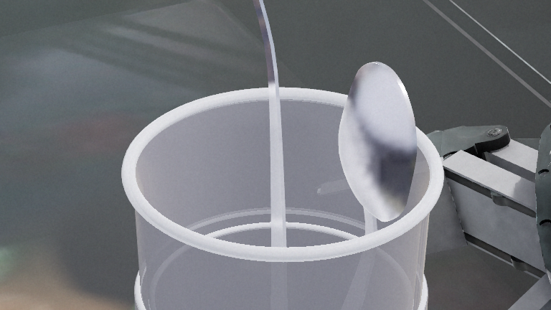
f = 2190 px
(1) What's the depth to point column 504, row 250? Roughly is fine. Spell it out.
Solution: sixty-one centimetres
(2) Tell me whether point column 537, row 140 is closer to the camera than the metal spoon at column 378, row 132. Reply YES or NO.
Solution: NO
(3) Seen from the camera, which is farther off, point column 527, row 235 or point column 397, row 153?
Solution: point column 527, row 235
(4) Tell me the distance from the viewpoint to point column 407, row 192. Roughly is fine. Spell it out.
Solution: fifty-one centimetres
(5) Depth of point column 373, row 145 from the viewer? Roughly is fine. Spell it out.
Solution: fifty-one centimetres
(6) please estimate depth for point column 395, row 96
Roughly is fine. Spell it out.
Solution: fifty centimetres
